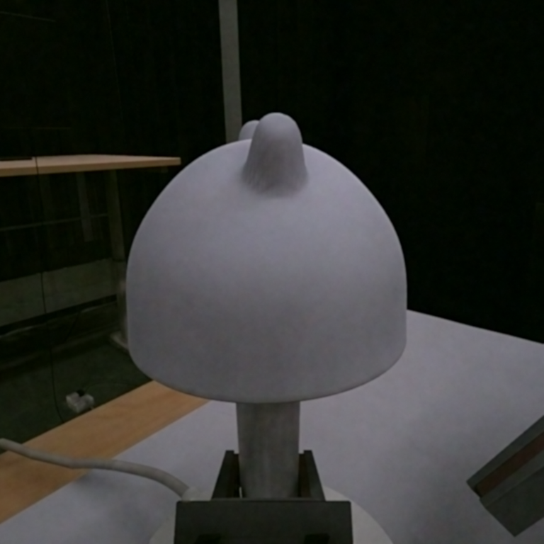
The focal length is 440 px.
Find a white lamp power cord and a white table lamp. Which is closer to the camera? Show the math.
White lamp power cord: pixel (109, 465), depth ≈ 28.2 cm
White table lamp: pixel (278, 239), depth ≈ 10.1 cm
Comparison: 10.1 < 28.2
Answer: white table lamp
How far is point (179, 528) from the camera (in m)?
0.067
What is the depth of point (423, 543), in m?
0.253
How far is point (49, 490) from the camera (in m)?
0.324
